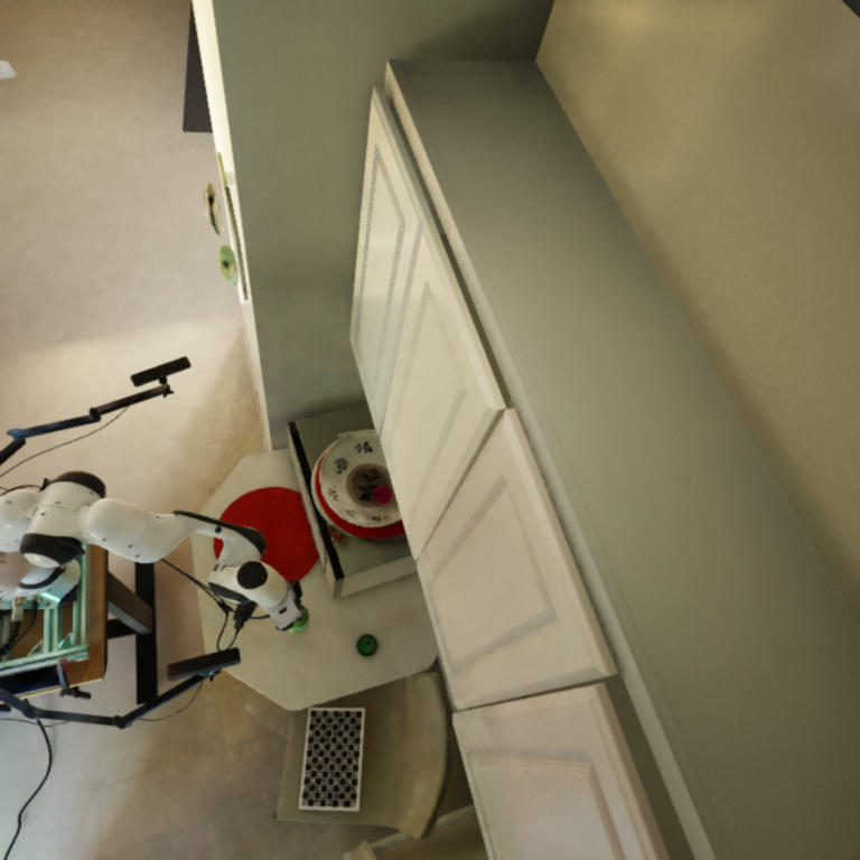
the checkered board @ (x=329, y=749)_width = 0.20 m
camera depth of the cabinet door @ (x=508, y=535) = 0.81 m
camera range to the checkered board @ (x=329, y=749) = 1.98 m
